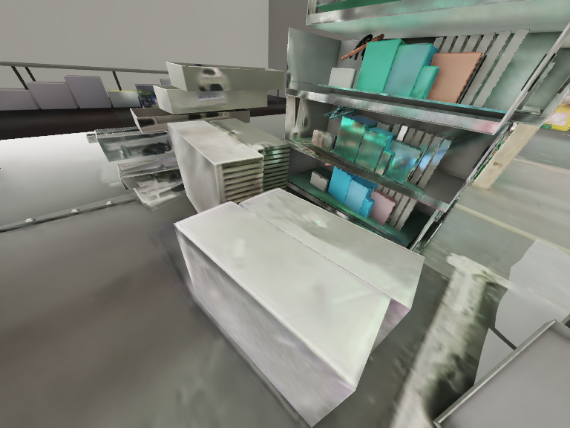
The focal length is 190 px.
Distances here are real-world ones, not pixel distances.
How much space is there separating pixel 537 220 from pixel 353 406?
0.586 metres

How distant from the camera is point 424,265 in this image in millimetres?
297

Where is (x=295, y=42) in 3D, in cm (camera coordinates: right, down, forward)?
(1.3, -21.2, 23.4)

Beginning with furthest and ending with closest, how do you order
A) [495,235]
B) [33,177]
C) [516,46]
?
[33,177]
[495,235]
[516,46]

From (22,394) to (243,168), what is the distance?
271mm

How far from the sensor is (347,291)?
0.125 m

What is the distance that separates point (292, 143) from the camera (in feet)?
0.932

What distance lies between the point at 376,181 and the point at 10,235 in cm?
53.5

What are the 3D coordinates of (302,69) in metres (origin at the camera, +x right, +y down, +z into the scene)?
(0.024, -0.197, 0.259)

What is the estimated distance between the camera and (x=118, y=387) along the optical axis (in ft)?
0.541

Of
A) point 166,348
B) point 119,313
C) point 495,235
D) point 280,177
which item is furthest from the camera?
point 495,235

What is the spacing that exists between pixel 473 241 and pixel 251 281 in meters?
0.434

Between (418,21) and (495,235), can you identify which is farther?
(495,235)

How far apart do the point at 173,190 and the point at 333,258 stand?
37.4 cm

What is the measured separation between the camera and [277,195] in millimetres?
216

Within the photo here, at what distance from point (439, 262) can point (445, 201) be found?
0.566 ft

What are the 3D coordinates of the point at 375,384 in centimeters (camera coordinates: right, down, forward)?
(8.6, 16.0, 17.8)

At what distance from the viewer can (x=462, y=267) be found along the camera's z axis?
298 mm

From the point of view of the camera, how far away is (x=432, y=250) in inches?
12.81

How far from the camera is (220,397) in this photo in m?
0.164

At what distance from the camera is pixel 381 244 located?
6.49 inches

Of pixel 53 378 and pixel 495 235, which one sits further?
pixel 495 235

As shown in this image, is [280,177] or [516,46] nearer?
[516,46]
